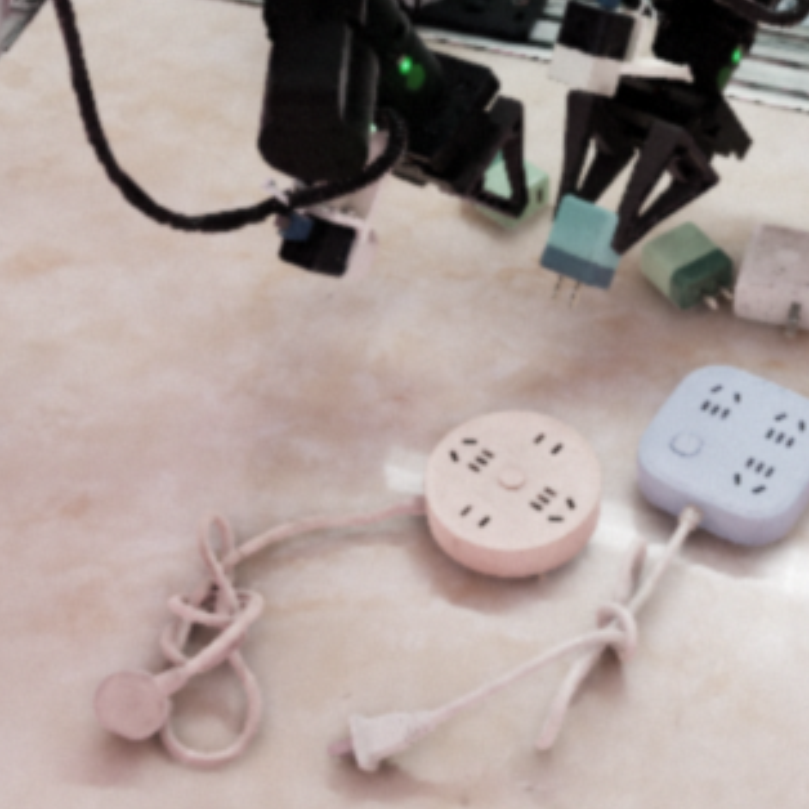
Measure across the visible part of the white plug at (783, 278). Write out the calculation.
Actual size ≈ 6.2 cm
Opposite edges: (773, 322), (796, 229)
Apparent size = √((796 − 773)² + (322 − 229)²) = 96 px
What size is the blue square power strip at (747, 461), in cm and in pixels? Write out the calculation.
Actual size ≈ 10.3 cm
Opposite edges: (662, 405), (808, 502)
Apparent size = √((808 − 662)² + (502 − 405)²) = 175 px
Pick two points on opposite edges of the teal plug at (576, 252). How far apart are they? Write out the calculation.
Actual size ≈ 4.5 cm
Opposite edges: (546, 241), (617, 267)
Apparent size = √((617 − 546)² + (267 − 241)²) = 76 px
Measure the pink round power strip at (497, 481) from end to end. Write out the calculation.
Actual size ≈ 10.4 cm
Opposite edges: (443, 440), (583, 546)
Apparent size = √((583 − 443)² + (546 − 440)²) = 176 px
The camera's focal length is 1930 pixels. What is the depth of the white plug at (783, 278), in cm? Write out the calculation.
Distance from the camera = focal length × actual size / apparent size = 1930 × 6.2 / 96 = 124.6 cm
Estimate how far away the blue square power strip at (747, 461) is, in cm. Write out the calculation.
Distance from the camera = focal length × actual size / apparent size = 1930 × 10.3 / 175 = 113.6 cm
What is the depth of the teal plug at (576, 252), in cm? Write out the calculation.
Distance from the camera = focal length × actual size / apparent size = 1930 × 4.5 / 76 = 114.3 cm
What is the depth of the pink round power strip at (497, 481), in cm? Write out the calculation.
Distance from the camera = focal length × actual size / apparent size = 1930 × 10.4 / 176 = 114.0 cm
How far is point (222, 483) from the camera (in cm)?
113.1
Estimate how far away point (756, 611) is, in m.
1.06
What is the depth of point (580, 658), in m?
1.00
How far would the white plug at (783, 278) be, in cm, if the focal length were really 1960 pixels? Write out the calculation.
Distance from the camera = focal length × actual size / apparent size = 1960 × 6.2 / 96 = 126.6 cm
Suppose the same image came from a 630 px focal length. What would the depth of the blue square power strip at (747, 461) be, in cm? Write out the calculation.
Distance from the camera = focal length × actual size / apparent size = 630 × 10.3 / 175 = 37.1 cm
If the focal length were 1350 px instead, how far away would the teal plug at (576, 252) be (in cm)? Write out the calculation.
Distance from the camera = focal length × actual size / apparent size = 1350 × 4.5 / 76 = 79.9 cm
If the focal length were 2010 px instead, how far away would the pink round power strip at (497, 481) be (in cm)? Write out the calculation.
Distance from the camera = focal length × actual size / apparent size = 2010 × 10.4 / 176 = 118.8 cm
